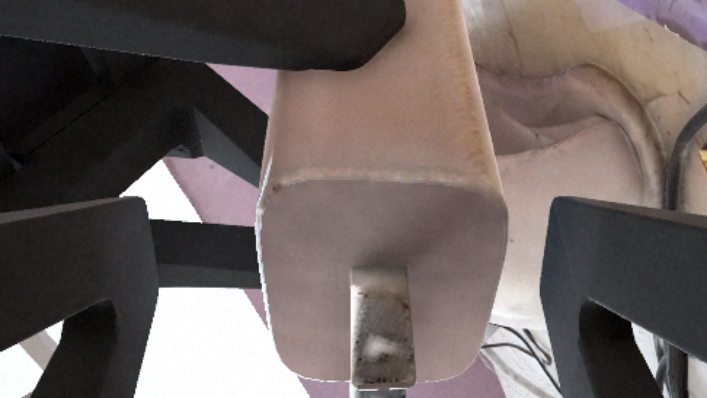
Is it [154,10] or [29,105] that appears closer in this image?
[154,10]

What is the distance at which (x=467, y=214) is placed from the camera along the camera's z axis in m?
0.069

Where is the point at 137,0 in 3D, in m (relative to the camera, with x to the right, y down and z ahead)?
(-0.025, -0.023, 0.076)

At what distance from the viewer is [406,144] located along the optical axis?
68mm

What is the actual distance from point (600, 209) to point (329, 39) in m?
0.035

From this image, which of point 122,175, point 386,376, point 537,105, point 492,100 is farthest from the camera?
point 492,100

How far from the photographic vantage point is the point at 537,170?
0.906 ft

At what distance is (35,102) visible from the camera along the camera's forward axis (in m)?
0.157

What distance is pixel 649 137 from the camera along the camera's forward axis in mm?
267

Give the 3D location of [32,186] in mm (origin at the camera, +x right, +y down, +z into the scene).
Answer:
(-61, -2, 127)

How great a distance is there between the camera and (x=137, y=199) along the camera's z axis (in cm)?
7.9

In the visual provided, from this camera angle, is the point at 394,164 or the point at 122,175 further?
the point at 122,175

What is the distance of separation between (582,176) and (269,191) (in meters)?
0.232

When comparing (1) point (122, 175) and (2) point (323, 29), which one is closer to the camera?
(2) point (323, 29)

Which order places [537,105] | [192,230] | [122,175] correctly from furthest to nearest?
[537,105] → [122,175] → [192,230]

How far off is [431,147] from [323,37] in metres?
0.019

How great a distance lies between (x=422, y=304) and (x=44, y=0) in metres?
0.056

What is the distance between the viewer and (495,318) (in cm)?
35.1

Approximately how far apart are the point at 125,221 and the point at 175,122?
0.075m

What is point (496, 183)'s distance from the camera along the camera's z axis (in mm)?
69

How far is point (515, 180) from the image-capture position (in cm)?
28.0

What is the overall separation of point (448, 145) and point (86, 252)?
0.037 meters

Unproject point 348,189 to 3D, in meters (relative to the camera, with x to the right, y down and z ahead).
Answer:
(0.000, -0.001, 0.066)
